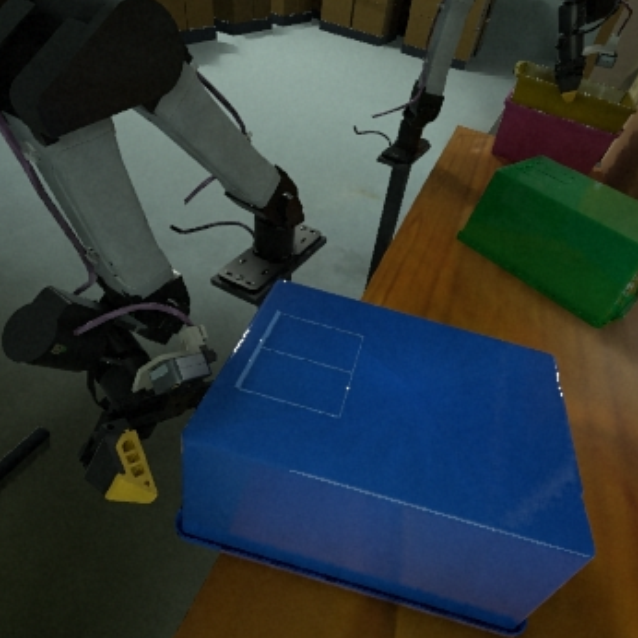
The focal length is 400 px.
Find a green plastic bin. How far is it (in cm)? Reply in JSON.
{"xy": [531, 218], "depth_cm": 68.2}
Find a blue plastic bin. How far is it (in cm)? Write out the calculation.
Location: (399, 480)
Edges: (203, 399), (586, 512)
Apparent span = √((586 - 203)² + (512 - 399)²) = 399 px
Actual span ≈ 27.5 cm
Depth = focal length × actual span / apparent span = 400 × 27.5 / 399 = 27.6 cm
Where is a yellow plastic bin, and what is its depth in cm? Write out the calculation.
Location: (620, 107)
Edges: (516, 80), (630, 115)
Apparent span = √((630 - 516)² + (115 - 80)²) = 119 px
Actual span ≈ 29.9 cm
Depth = focal length × actual span / apparent span = 400 × 29.9 / 119 = 100.5 cm
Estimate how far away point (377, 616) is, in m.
0.33
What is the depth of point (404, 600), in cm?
33.8
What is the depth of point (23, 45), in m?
0.29
